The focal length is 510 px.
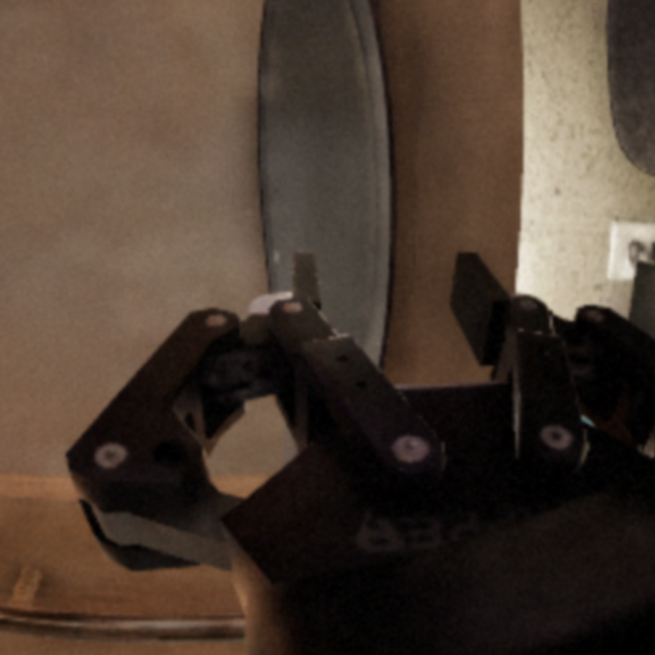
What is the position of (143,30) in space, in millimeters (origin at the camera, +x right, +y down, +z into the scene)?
(-165, -265, 385)

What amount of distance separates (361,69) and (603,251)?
1.632 feet

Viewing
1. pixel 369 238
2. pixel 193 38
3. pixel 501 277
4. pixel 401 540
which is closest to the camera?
pixel 401 540

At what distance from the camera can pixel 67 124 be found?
0.39 metres

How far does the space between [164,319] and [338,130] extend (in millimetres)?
317

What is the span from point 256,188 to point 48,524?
34.3 centimetres

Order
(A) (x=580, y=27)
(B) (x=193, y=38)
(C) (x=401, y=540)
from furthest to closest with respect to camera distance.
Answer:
(A) (x=580, y=27), (B) (x=193, y=38), (C) (x=401, y=540)

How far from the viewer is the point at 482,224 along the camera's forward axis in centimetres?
20.2

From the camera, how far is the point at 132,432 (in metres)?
0.08

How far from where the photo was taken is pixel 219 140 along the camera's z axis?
428mm

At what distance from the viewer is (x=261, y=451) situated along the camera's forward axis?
0.52m

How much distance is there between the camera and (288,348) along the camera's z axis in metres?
0.11

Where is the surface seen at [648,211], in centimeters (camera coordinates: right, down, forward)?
(40.5, -13.6, 54.6)

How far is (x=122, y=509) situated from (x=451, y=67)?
0.19 m

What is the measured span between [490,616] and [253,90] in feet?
1.50

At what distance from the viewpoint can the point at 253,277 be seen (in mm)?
469

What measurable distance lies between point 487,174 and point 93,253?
0.37 metres

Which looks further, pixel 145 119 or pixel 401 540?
pixel 145 119

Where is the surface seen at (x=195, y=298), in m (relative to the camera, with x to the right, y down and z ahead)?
(-0.122, -0.026, 0.463)

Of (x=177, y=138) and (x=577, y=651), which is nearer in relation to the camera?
(x=577, y=651)

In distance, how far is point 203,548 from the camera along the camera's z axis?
0.255 ft

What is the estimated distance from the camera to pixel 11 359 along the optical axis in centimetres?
44.0

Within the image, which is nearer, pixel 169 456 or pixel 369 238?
pixel 169 456
